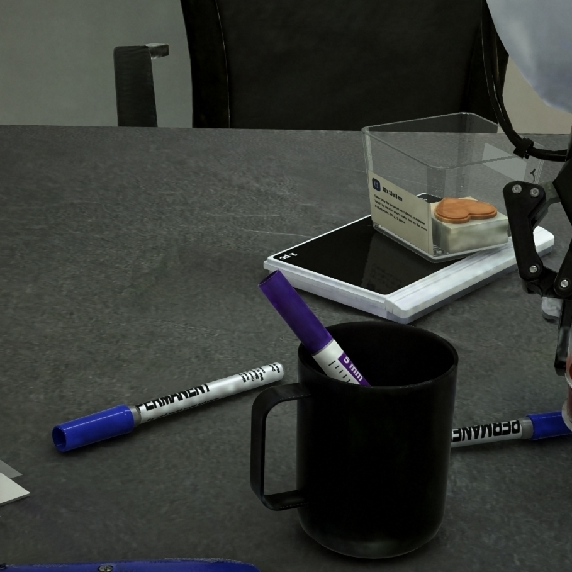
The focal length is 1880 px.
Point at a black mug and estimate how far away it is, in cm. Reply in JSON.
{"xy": [377, 450], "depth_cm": 94.5}
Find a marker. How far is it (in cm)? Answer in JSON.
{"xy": [255, 377], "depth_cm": 115.5}
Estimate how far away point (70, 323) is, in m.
1.241
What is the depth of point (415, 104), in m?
2.357
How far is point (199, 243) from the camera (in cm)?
137.7
